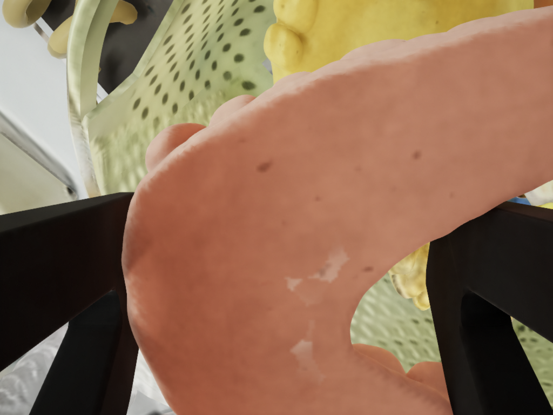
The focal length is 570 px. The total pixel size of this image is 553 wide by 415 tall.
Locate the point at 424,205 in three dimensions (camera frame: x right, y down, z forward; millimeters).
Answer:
(14, 0, 55)

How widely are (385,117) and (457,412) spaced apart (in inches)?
1.48

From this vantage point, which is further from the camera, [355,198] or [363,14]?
[363,14]

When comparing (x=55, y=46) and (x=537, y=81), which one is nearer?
(x=537, y=81)

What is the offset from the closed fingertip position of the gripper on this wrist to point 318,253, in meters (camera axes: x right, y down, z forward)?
(0.003, 0.001, -0.021)

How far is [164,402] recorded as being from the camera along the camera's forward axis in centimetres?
28.2

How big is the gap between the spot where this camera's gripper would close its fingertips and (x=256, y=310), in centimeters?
1.9

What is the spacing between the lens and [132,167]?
0.474 ft

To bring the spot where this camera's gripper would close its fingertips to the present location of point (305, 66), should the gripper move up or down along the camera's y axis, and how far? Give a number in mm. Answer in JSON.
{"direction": "up", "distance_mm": 44}

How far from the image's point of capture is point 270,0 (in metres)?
0.180

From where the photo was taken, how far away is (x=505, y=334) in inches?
2.56

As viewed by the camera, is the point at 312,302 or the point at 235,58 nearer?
the point at 312,302

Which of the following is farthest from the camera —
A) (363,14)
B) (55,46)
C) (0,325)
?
(55,46)

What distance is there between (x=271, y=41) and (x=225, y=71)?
1.35 inches

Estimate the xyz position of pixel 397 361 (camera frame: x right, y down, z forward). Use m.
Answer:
(0.018, 0.022, 0.083)

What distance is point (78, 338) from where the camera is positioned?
0.065 meters

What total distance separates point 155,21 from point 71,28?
116 mm

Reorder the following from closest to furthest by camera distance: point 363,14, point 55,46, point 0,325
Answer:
point 0,325 → point 363,14 → point 55,46

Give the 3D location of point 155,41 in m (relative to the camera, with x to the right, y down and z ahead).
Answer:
(-0.027, -0.036, 0.125)

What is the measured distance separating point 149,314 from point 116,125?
0.260 ft

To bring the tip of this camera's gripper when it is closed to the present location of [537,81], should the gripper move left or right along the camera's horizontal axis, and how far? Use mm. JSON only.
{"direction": "right", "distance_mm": 21}

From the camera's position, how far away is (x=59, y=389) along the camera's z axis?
6.1 cm

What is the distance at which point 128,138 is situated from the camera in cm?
14.2

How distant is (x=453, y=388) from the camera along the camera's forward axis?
68 millimetres

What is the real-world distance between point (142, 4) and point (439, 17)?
0.111 meters

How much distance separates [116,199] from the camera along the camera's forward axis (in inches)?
2.55

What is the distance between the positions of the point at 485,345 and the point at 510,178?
0.021m
